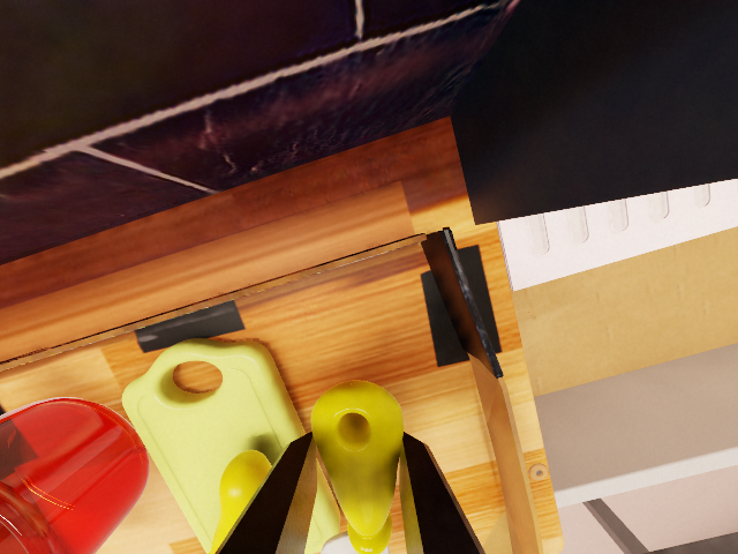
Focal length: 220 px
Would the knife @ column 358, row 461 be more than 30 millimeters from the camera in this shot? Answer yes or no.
yes
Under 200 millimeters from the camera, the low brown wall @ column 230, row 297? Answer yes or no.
yes
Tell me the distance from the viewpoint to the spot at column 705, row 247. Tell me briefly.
It's 206 millimeters away.
